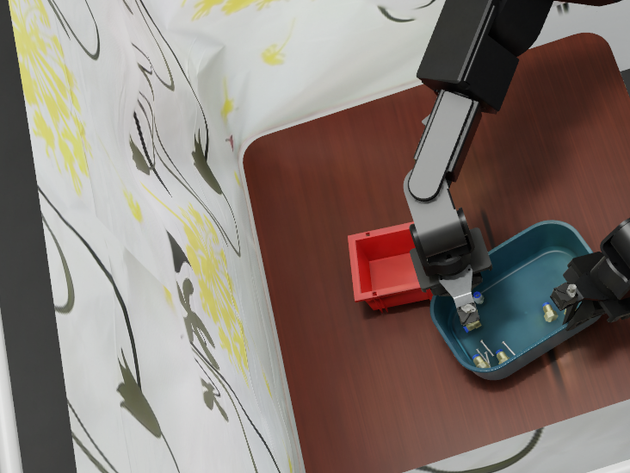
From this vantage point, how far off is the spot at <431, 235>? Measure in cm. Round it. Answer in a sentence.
The z-distance from the camera to the spot at <431, 235> is 212 cm.

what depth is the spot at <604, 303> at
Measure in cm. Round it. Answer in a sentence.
The spot at <604, 303> has a depth from the camera of 217 cm.

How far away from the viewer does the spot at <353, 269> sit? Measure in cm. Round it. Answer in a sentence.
From the lens, the spot at <353, 269> is about 239 cm away.

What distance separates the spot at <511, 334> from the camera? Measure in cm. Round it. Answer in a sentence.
The spot at <511, 334> has a depth from the camera of 234 cm.

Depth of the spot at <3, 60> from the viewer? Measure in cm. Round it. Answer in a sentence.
The range from the camera to the spot at <3, 60> is 384 cm.

